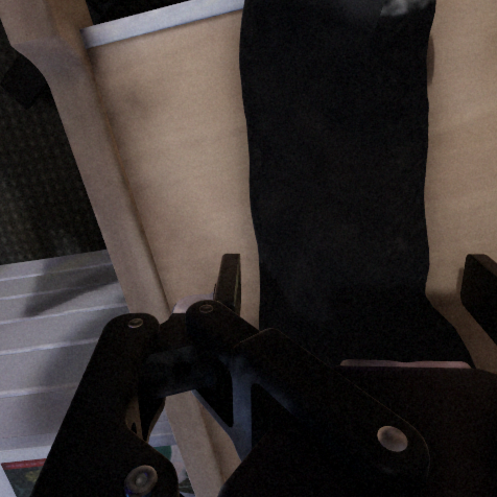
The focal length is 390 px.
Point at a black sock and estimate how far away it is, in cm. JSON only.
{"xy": [316, 6], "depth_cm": 12.8}
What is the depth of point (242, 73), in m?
0.149
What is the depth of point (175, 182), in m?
0.179
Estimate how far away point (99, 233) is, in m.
0.961
